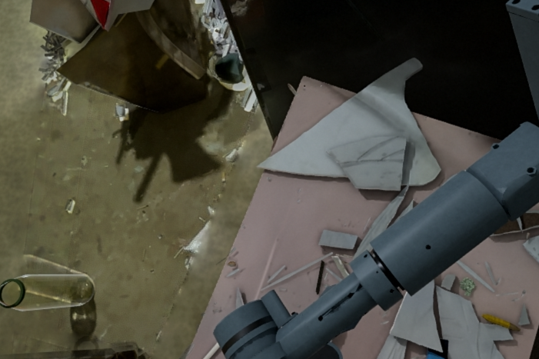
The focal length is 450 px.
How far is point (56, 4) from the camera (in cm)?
134.8
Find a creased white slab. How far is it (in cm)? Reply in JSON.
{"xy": [370, 159], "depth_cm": 72.4}
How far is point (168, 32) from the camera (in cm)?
160.4
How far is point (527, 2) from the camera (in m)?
0.281
